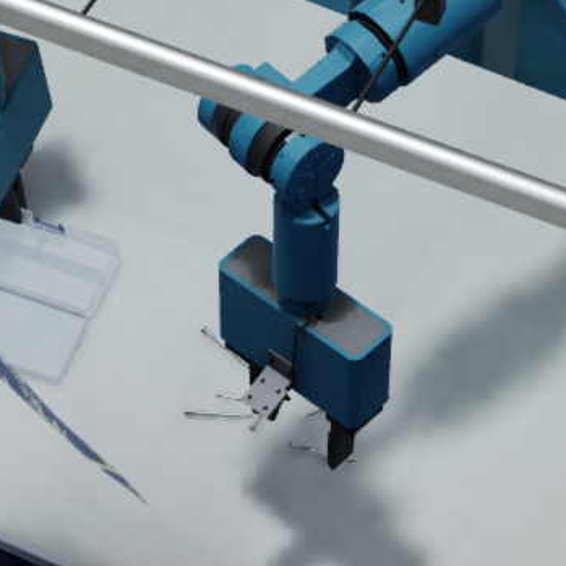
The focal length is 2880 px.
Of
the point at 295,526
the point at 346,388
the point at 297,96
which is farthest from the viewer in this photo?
the point at 295,526

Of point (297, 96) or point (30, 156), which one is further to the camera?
point (30, 156)

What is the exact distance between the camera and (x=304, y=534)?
237.2cm

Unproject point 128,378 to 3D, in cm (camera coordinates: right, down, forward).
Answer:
(-13.1, 8.2, 245.1)

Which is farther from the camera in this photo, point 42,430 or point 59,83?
point 59,83

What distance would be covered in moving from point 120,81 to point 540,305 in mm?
440

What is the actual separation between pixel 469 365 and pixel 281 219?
0.432m

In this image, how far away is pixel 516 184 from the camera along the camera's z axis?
136.8 cm

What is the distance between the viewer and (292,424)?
7.956ft

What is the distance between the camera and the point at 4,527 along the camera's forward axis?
2380 mm

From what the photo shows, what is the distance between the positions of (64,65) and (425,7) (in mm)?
1175

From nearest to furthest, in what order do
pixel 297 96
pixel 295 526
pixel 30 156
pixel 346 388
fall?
pixel 297 96
pixel 346 388
pixel 295 526
pixel 30 156

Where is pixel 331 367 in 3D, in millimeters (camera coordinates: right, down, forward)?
(36, 63, 2141)

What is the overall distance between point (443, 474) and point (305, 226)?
410mm

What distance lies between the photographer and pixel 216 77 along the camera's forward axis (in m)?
1.403

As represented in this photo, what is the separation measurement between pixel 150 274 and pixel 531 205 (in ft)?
3.812

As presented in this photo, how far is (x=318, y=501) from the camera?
2.387 meters

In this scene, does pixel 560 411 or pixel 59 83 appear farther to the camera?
pixel 59 83

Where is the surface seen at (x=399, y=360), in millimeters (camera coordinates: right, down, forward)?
(100, 66, 2455)

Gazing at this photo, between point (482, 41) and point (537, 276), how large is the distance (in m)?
0.413

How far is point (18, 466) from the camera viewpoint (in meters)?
2.410

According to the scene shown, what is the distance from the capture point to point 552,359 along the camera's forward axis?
8.046ft

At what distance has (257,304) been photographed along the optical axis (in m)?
2.164
